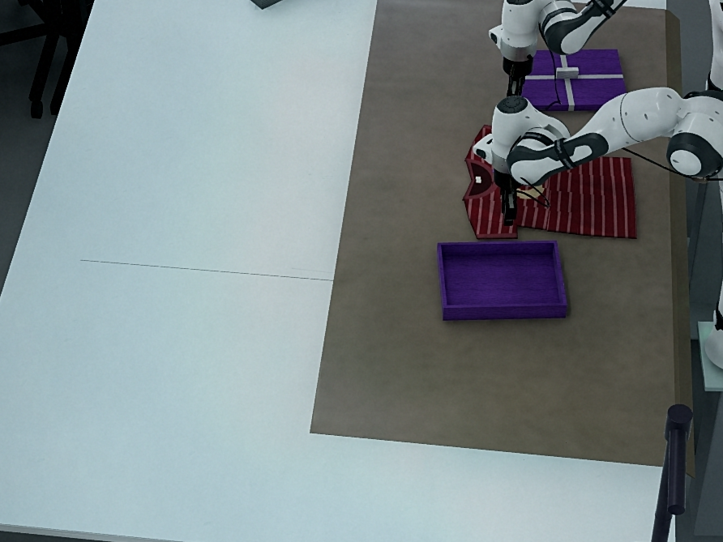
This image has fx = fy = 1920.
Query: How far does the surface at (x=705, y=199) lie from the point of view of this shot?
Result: Around 5.16m.
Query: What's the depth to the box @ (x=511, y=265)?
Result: Around 4.54m.
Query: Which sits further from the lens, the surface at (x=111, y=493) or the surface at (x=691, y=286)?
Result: The surface at (x=691, y=286).
